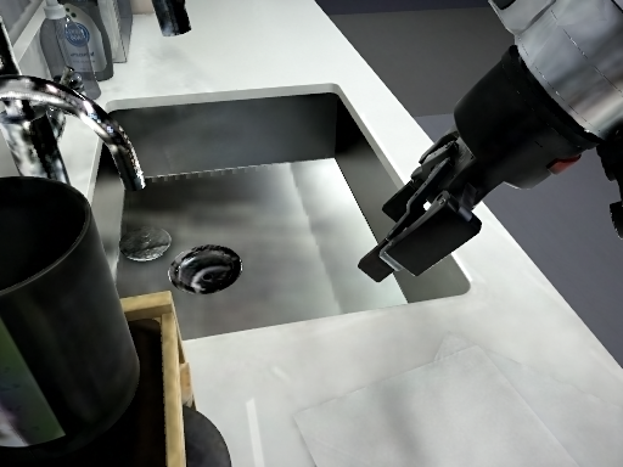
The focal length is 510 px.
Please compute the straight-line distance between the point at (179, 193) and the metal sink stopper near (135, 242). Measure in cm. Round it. About 16 cm apart.
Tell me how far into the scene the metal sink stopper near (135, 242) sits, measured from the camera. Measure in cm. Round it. Somewhere near 82 cm.
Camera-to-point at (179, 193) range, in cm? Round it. I'd estimate 95 cm.
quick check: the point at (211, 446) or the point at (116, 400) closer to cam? That's the point at (116, 400).
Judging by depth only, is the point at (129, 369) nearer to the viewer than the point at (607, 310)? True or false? True
